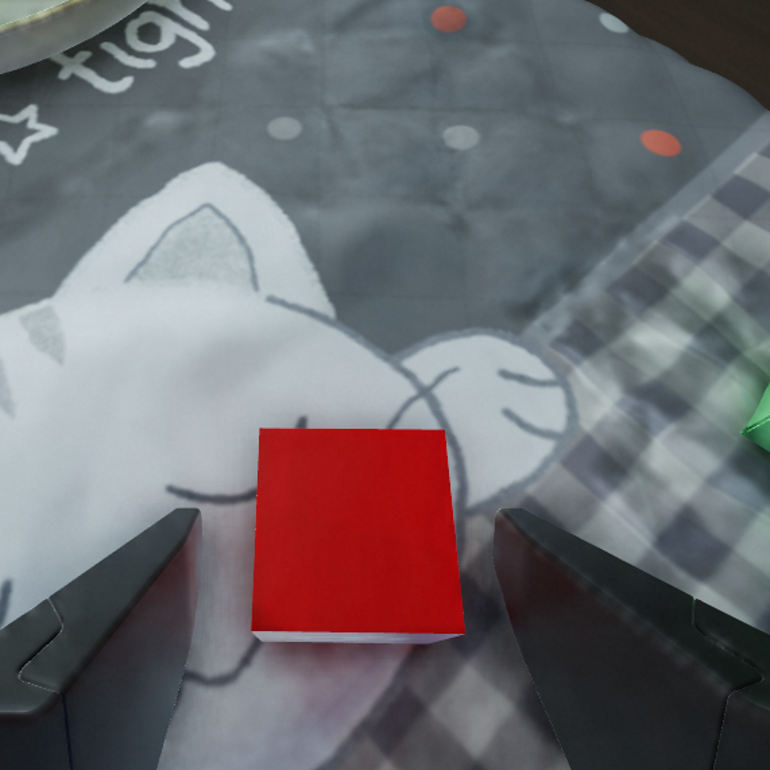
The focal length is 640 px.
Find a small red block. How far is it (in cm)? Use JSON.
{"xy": [395, 581], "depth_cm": 9.1}
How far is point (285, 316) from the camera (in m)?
0.144
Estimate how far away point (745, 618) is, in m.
0.114
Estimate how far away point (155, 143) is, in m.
0.167
